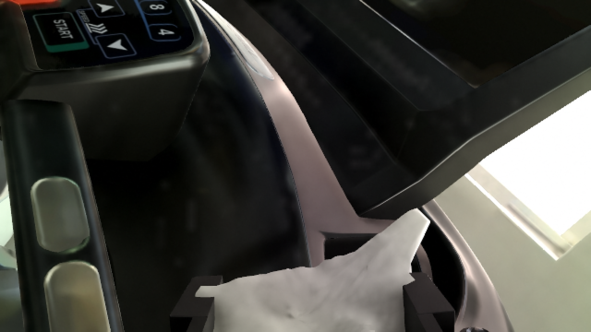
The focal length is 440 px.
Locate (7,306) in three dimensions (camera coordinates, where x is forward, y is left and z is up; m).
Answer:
(1.057, 0.685, -0.335)

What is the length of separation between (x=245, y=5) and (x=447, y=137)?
0.36 metres

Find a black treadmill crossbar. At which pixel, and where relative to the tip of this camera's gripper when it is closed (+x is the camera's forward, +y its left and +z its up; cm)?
(46, 167), offset (14.4, 14.6, 3.4)

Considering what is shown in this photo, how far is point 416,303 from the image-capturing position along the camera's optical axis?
0.09 meters

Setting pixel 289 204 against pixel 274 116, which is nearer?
pixel 289 204

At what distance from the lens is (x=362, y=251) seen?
0.351ft

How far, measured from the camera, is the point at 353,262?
0.347ft

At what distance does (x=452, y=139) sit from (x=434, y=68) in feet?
0.30

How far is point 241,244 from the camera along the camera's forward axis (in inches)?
13.28

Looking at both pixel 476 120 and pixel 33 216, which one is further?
pixel 476 120

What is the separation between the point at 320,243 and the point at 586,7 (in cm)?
45.4

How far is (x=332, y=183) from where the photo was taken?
439mm

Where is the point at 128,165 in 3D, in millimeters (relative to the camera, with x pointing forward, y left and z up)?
(374, 141, 0)

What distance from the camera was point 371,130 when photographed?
19.29 inches

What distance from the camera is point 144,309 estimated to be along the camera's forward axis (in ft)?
1.01

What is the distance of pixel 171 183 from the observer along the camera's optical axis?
0.36 meters

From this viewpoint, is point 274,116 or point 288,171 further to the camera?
point 274,116

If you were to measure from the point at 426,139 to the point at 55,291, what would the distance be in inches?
14.16
